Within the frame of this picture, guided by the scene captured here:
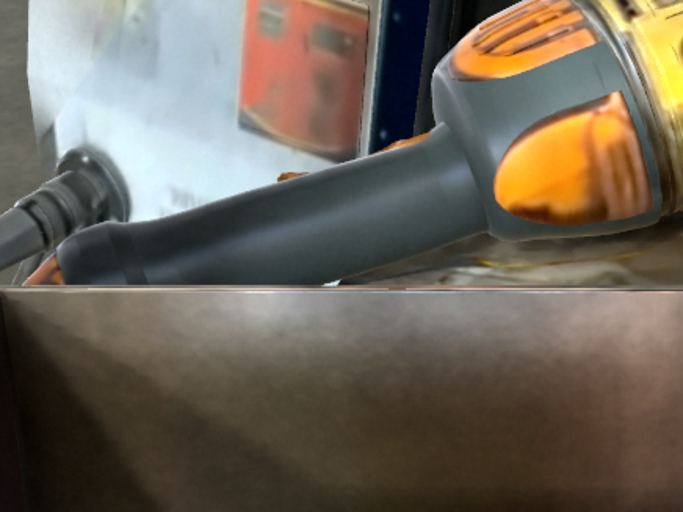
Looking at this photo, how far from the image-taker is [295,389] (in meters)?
0.431

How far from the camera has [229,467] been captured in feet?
1.454

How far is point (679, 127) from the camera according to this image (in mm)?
697

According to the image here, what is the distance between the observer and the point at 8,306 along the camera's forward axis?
0.426 metres

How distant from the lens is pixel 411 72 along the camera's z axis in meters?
1.470

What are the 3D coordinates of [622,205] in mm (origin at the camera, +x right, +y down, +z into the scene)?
(103, -18, 701)

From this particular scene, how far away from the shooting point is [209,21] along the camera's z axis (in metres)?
1.539

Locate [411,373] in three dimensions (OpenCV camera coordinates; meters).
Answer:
(0.015, 0.026, 0.426)

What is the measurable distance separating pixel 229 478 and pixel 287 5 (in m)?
1.062

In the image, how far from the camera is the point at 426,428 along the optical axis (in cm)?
43.3

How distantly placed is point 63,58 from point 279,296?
4.182ft

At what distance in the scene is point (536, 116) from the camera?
0.691m

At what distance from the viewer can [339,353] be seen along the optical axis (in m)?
0.425

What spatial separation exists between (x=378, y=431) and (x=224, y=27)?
1120mm

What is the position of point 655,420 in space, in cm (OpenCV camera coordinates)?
(7.0, 3.7, 42.7)
